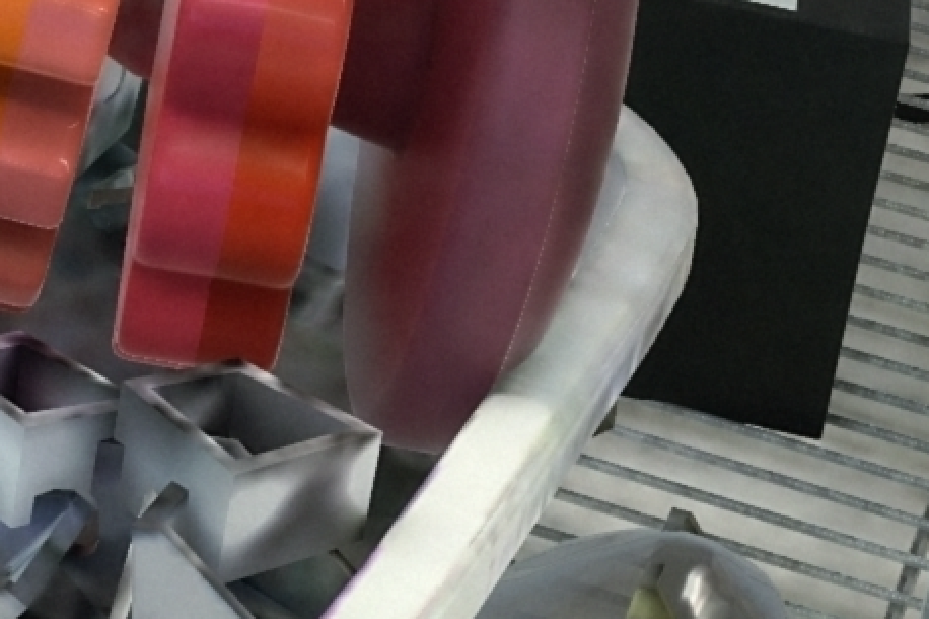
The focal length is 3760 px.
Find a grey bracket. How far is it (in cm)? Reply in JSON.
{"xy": [270, 506], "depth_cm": 63.2}
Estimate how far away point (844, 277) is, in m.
0.98
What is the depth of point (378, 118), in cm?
73.1
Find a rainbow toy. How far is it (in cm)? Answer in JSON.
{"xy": [473, 216], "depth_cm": 67.6}
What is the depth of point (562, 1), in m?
0.67
